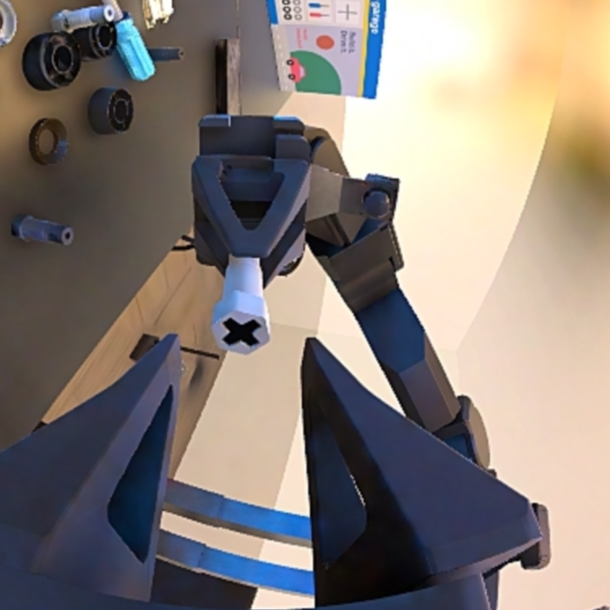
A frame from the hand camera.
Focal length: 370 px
Camera-to-white bolt at <234, 328> range, in m? Tell me briefly. 0.124 m from the camera.
How far is the printed box at <344, 4> from where the picture was taken, in m? Tell me briefly. About 0.701 m.
distance camera the blue screwdriver at <128, 39>
Use m. Answer in a sentence. The depth is 0.251 m.
